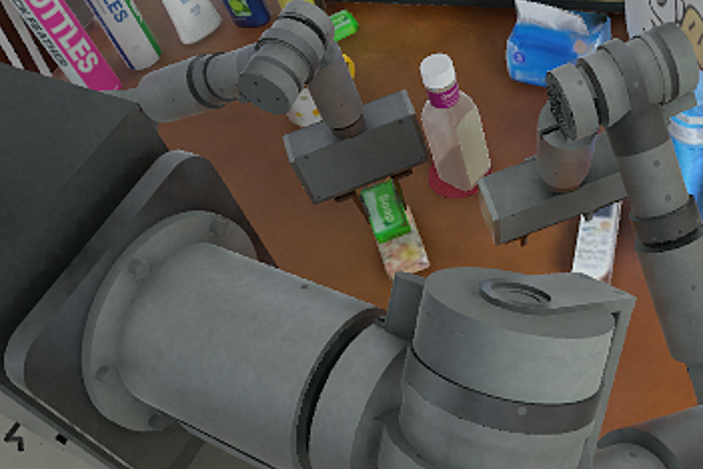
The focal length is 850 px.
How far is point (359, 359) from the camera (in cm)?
42.5
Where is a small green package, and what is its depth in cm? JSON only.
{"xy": [381, 199], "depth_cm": 109.2}
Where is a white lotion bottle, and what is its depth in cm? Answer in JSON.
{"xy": [197, 23], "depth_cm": 146.1}
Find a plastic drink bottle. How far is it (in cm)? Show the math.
Position in the image: (463, 141)
Opposite edges: (428, 143), (482, 127)
Size in pixels = √((482 - 428)² + (143 - 127)²) = 56 px
Physical size ≈ 7.4 cm
Depth = focal length × physical size / size in pixels = 850 × 7.4 / 56 = 112.3 cm
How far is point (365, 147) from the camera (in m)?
0.966
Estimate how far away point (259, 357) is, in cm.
43.5
